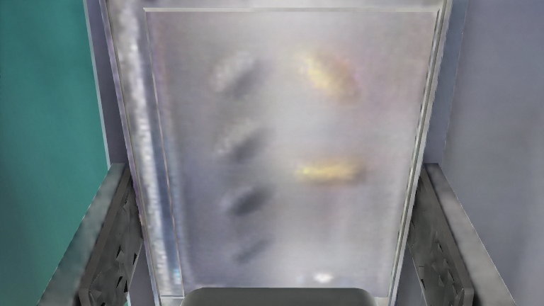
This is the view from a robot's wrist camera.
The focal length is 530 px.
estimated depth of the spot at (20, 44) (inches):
8.1
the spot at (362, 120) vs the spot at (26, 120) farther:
spot at (26, 120)
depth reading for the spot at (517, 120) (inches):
6.4
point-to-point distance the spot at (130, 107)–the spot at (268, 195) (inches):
1.7
